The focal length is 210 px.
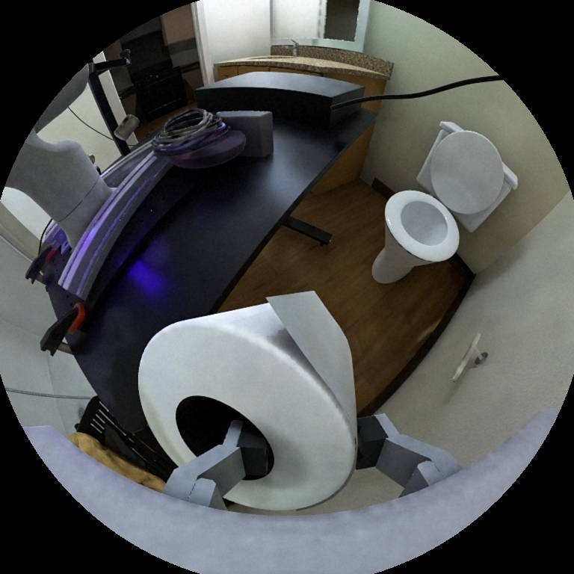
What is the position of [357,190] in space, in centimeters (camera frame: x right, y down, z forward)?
(51.8, -70.4, 134.4)

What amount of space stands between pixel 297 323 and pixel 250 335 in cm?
1.6

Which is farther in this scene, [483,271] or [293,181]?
[483,271]

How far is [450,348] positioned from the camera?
24.78 inches

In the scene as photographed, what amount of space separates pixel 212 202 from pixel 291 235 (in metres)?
0.911

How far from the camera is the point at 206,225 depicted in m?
0.260

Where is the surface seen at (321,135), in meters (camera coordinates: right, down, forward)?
(0.078, -0.340, 0.373)

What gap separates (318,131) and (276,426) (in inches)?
20.86

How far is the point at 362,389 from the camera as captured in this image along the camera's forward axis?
827mm

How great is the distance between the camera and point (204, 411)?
0.090m

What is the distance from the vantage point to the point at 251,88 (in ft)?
1.149

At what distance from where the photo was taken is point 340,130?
0.393 m

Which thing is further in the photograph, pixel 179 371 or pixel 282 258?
pixel 282 258

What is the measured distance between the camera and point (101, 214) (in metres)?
0.206

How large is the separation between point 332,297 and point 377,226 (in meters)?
0.599

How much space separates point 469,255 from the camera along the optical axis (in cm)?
94.8

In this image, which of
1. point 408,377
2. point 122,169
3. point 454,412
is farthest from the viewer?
point 408,377
